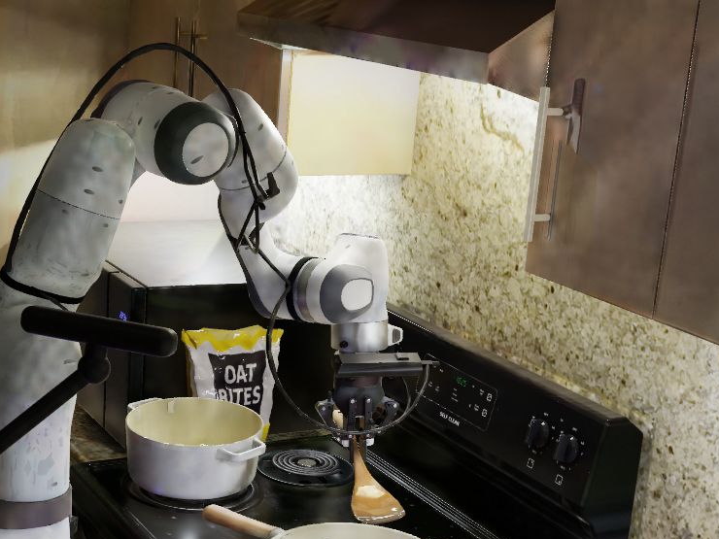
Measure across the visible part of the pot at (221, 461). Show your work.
Real size ≈ 24.2 cm
Edge pixels: (127, 448), (265, 448)
Apparent size = 265 - 127 = 138 px
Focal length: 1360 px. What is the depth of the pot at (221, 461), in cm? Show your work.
Depth = focal length · real size / apparent size = 1360 · 24.2 / 138 = 238.5 cm
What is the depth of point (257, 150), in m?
1.792
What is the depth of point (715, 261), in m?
1.549
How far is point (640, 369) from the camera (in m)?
2.106
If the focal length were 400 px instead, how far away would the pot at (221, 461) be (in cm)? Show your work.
Depth = focal length · real size / apparent size = 400 · 24.2 / 138 = 70.1 cm
